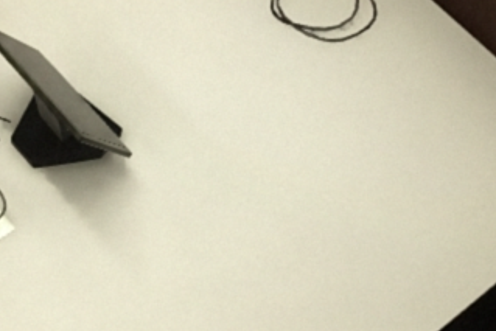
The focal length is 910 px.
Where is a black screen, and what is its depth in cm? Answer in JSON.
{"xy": [50, 114], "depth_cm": 141.8}
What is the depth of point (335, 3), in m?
1.734
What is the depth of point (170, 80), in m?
1.588
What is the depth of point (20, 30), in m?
1.592
